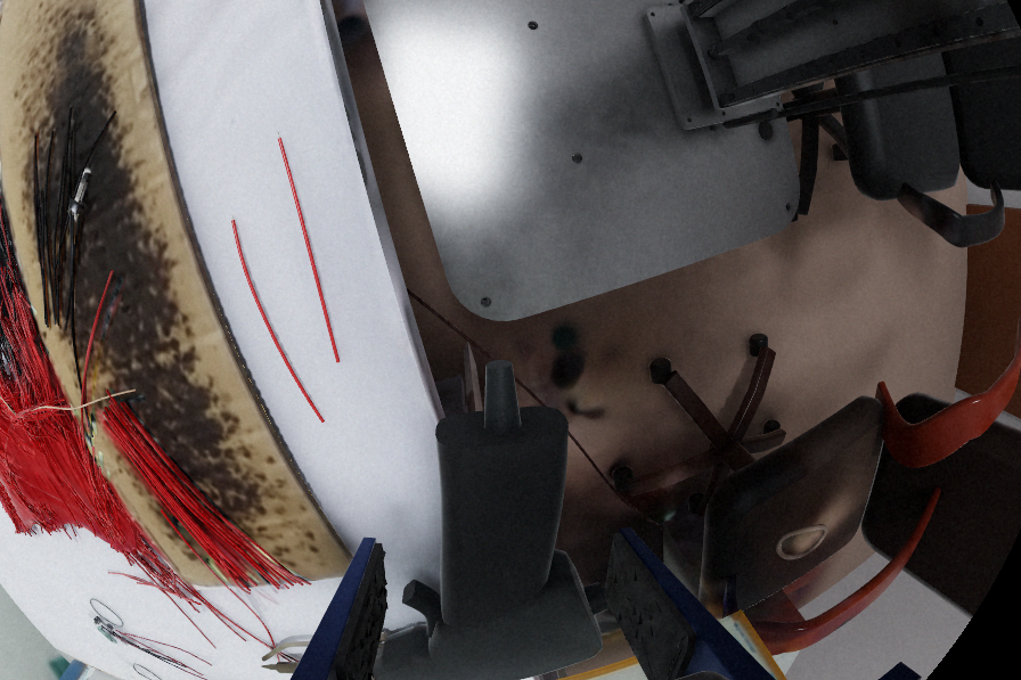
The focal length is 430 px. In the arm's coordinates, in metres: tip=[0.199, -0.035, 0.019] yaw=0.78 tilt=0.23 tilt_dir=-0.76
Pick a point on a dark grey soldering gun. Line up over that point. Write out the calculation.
Dark grey soldering gun: at (509, 463)
Going straight down, the gripper lands at: (494, 536)
Gap right in the image ≈ 0.003 m
Gap up in the image ≈ 0.030 m
Image right, in the arm's axes = (cos(yaw), sin(yaw)) = (cos(0.78), sin(0.78)) = (0.711, 0.703)
Image up, in the arm's axes = (-sin(yaw), cos(yaw)) = (-0.703, 0.711)
Move = gap right × image right + gap up × image up = 0.003 × (0.711, 0.703) + 0.030 × (-0.703, 0.711) = (-0.019, 0.023) m
Target = tip + move = (0.199, -0.035) + (-0.019, 0.023) = (0.180, -0.012) m
Distance to move = √((-0.019)² + 0.023²) = 0.030 m
Lined up before the move (within 0.02 m)? 0.030 ≥ 0.02, so no
